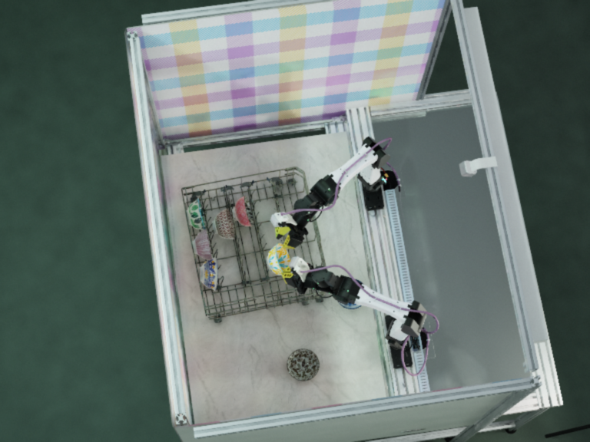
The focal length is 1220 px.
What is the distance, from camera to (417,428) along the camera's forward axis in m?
4.36

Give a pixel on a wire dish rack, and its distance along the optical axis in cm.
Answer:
[306,301], 447.2 cm

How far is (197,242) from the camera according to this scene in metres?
4.42

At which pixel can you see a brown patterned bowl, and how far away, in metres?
(224,222), 4.426 metres

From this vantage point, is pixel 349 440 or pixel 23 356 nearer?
pixel 349 440

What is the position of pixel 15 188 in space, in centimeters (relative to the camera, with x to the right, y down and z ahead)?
(-124.0, -14.5, 540.7)

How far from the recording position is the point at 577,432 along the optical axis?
5.14m

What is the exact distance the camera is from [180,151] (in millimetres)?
4691

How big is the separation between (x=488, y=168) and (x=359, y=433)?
1158mm

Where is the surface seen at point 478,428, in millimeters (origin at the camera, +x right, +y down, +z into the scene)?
(667, 753, 4414)

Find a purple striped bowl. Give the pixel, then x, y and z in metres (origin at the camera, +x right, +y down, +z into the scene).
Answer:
(204, 249), at (-0.326, 0.101, 4.402)

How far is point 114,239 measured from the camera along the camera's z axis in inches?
210.52

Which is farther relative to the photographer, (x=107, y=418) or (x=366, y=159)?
(x=107, y=418)

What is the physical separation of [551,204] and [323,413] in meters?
2.32

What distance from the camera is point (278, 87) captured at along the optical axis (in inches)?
174.36

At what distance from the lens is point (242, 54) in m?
4.11

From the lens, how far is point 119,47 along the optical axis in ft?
18.42

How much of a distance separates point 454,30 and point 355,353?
1.91 m

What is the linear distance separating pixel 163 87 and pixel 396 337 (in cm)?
120.1

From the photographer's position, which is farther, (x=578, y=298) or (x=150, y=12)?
(x=150, y=12)
